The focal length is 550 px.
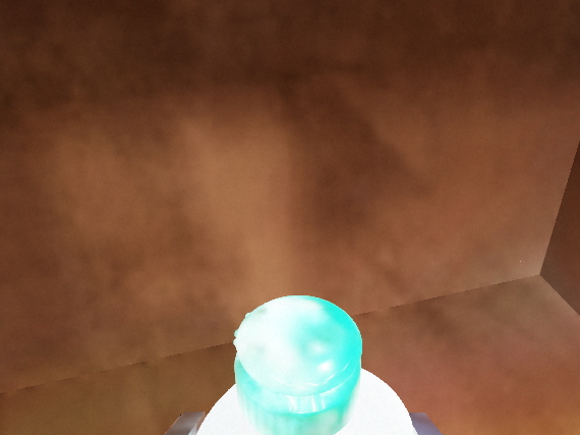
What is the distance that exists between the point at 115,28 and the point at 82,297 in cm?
19.3

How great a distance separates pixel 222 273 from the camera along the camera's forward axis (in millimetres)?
419

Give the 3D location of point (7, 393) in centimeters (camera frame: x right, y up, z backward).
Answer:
(-21.2, -13.2, -42.7)

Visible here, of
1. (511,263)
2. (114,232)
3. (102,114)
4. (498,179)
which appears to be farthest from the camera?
(511,263)

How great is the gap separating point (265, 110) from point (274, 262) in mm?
126

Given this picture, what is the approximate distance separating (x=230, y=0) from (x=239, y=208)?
141mm

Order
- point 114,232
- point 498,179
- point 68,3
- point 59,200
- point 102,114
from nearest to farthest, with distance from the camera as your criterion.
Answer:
point 68,3 < point 102,114 < point 59,200 < point 114,232 < point 498,179

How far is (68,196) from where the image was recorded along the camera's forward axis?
1.155 ft

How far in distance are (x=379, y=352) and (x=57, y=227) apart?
0.260 m

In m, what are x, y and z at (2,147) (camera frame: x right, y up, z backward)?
(-0.166, 0.041, -0.325)

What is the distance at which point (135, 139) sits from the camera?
13.47 inches

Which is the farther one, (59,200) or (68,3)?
(59,200)

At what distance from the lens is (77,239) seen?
0.371 m

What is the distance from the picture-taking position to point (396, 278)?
0.472 m

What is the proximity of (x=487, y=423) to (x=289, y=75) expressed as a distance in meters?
0.280

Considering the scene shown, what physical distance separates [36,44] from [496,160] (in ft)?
1.077

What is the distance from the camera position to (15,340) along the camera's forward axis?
0.404 meters

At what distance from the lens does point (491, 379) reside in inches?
16.65

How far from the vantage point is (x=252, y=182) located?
381 millimetres

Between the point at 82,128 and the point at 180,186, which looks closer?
the point at 82,128

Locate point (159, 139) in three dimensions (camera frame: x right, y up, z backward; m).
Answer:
(-0.081, 0.049, -0.346)

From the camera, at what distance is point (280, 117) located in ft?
1.177

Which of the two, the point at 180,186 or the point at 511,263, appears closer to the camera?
the point at 180,186
